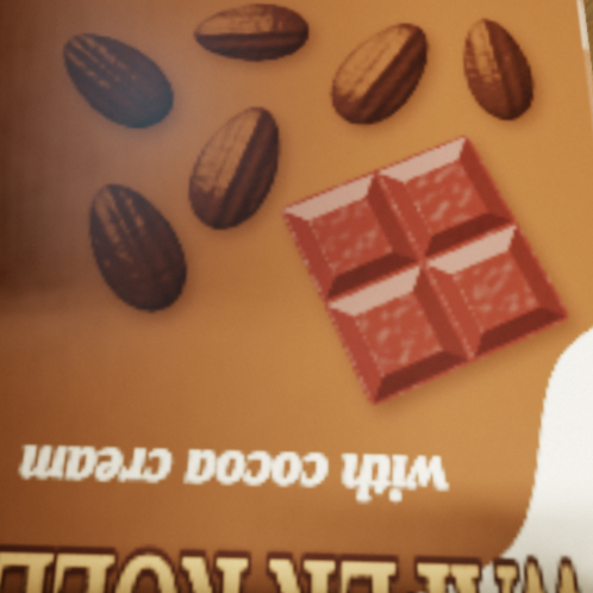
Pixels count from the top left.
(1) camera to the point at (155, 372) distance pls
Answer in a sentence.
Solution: It's about 8.2cm away.
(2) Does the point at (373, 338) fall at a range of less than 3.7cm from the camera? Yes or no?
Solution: no
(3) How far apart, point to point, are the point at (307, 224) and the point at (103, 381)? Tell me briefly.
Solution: Around 2.8cm.
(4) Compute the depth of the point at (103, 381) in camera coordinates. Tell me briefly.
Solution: Close to 8.2cm.
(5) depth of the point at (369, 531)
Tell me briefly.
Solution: 7.9cm.
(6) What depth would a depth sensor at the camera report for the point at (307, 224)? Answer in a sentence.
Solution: The depth is 8.8cm.
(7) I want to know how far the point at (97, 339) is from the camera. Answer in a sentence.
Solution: It's roughly 8.3cm from the lens.
